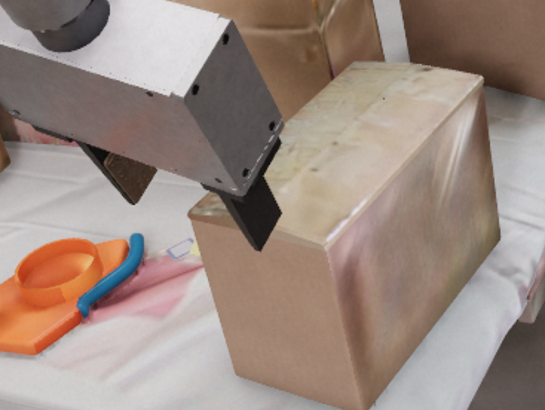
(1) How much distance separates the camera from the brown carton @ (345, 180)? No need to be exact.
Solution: about 76 cm
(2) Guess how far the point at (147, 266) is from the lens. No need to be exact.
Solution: about 100 cm
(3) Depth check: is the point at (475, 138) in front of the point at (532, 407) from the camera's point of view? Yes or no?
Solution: yes
